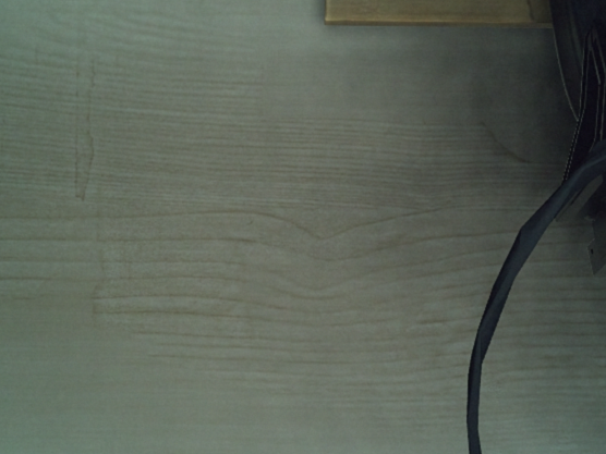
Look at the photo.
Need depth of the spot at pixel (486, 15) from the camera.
~40.9 cm.
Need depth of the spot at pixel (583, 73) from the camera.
~36.6 cm.
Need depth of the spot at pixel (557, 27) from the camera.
~39.2 cm.
